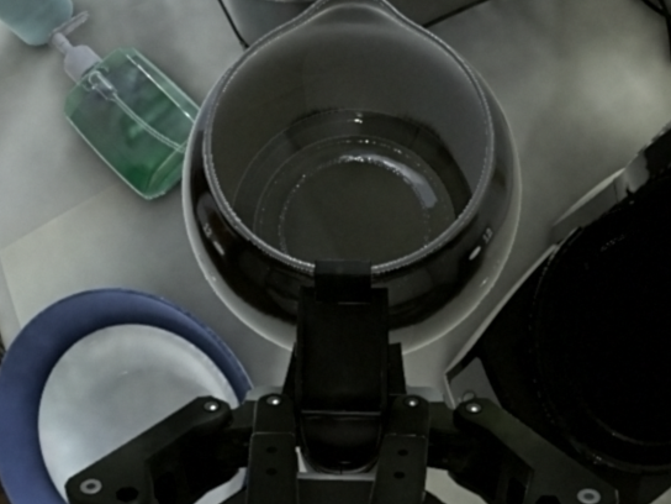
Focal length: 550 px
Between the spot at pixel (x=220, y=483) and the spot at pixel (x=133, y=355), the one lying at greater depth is the spot at pixel (x=133, y=355).
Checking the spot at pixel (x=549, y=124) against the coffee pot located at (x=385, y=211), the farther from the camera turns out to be the spot at pixel (x=549, y=124).
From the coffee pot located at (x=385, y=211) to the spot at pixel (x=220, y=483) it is 0.188 meters.
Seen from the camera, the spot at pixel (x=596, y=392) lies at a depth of 0.277 meters.
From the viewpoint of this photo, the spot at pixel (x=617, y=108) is 0.370 meters away.
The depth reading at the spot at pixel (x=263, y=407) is 0.161 meters.
